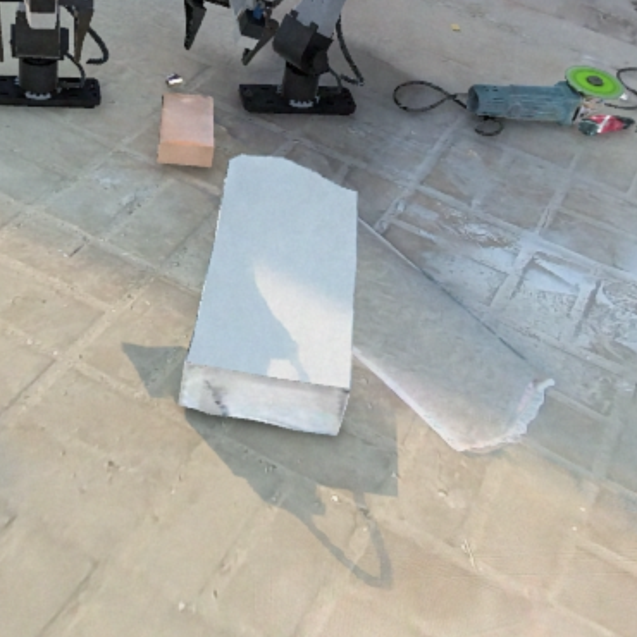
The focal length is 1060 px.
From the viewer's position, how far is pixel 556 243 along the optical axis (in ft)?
5.56

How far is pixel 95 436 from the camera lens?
124.4 cm

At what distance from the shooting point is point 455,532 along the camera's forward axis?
1.24m

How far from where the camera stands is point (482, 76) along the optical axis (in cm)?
204.2

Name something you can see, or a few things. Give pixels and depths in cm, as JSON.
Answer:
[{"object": "blue green angle grinder", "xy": [491, 100], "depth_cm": 188.8}, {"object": "white block", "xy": [260, 341], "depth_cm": 128.9}, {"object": "orange brick", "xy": [195, 133], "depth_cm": 164.4}]

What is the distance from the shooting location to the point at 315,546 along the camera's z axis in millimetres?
1191

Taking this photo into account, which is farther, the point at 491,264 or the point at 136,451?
the point at 491,264

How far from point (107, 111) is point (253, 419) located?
69.2 cm

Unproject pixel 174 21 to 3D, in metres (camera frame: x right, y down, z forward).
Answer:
(-0.271, -0.559, 1.991)

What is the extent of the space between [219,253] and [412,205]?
425mm

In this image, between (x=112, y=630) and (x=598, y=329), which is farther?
(x=598, y=329)

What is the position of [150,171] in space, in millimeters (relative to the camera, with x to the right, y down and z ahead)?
(-261, -228, 1641)

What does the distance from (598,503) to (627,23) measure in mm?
1378

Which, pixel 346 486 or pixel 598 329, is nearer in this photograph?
pixel 346 486

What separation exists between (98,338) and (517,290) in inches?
24.62

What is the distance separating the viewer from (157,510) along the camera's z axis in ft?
3.89

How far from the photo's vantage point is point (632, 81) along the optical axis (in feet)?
6.98

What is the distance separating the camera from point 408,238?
163.4 cm
